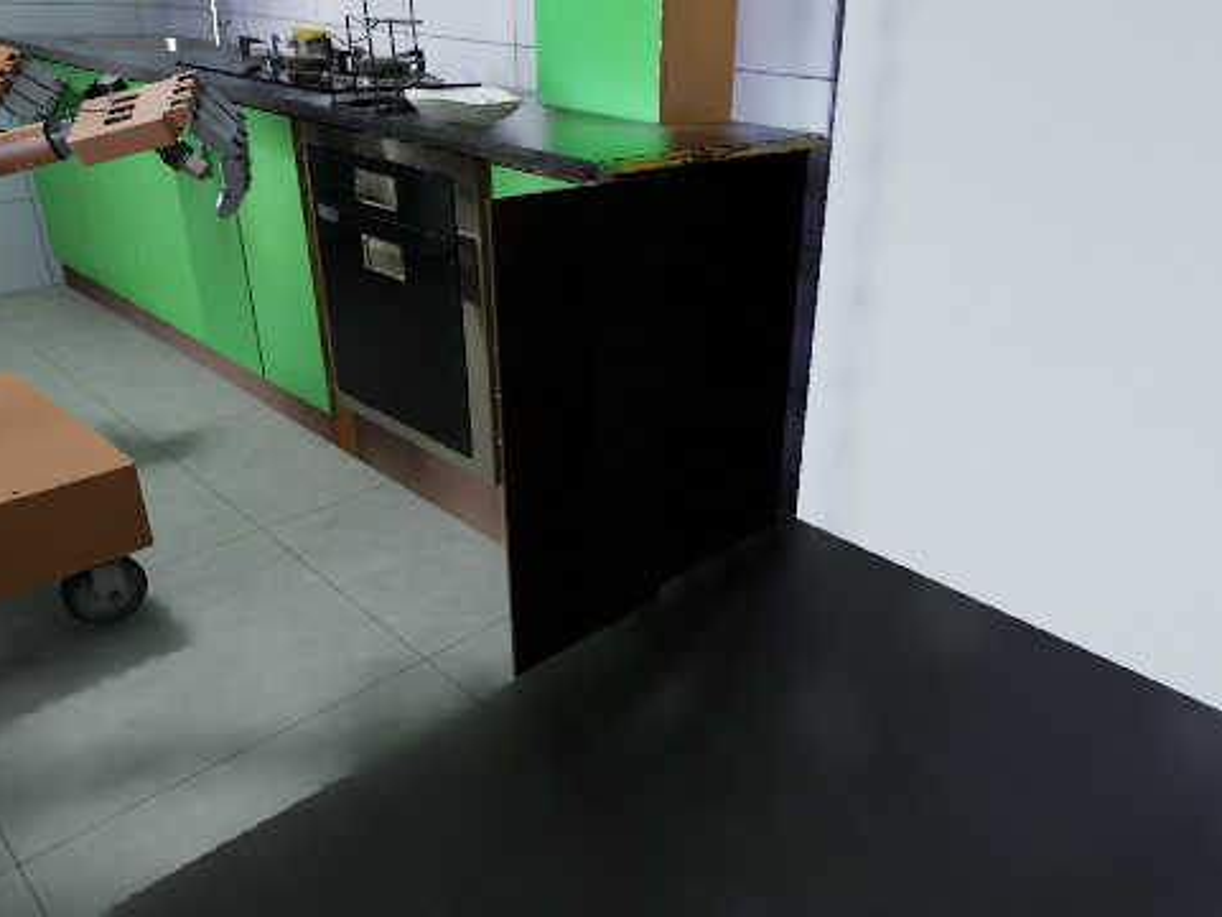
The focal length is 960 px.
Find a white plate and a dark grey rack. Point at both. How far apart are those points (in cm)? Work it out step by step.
White plate: pixel (490, 95), depth ≈ 175.1 cm
Dark grey rack: pixel (378, 113), depth ≈ 169.4 cm
Gap across the image ≈ 19.2 cm
Depth gap = 175.1 - 169.4 = 5.7 cm
Distance = √(gap across the image² + depth gap²) = √(19.2² + 5.7²) = 20.0 cm
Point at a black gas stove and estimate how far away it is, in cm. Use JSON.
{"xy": [286, 80], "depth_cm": 209.6}
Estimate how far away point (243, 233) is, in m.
2.297
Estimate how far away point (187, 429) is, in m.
2.407
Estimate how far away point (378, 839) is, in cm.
129.5
